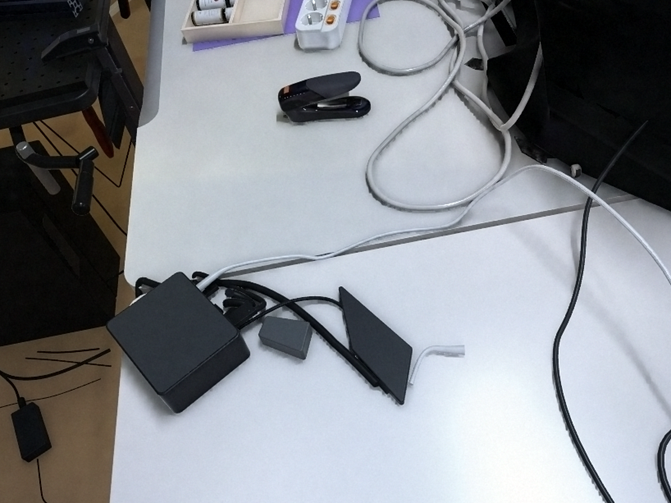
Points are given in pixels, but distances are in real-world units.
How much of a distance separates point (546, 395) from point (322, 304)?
0.26 m

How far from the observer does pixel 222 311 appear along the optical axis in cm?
70.0

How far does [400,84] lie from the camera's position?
3.069ft

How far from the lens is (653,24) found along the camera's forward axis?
62.0cm

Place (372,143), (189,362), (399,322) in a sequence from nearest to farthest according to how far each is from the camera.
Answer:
(189,362) → (399,322) → (372,143)

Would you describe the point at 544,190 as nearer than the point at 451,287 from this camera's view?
No

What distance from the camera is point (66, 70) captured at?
938mm

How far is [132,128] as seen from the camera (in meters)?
1.34

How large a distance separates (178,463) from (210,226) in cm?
32.2

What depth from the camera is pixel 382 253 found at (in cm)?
74.0

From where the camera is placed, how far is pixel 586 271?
686 millimetres

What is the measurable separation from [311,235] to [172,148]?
0.967 ft

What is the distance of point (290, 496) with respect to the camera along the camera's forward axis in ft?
1.88

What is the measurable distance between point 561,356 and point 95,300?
1245 millimetres

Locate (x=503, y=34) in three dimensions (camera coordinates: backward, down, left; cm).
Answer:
(-115.6, -40.7, -31.4)

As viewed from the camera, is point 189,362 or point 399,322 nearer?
point 189,362

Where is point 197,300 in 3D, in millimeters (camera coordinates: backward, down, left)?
(-669, 56, 156)
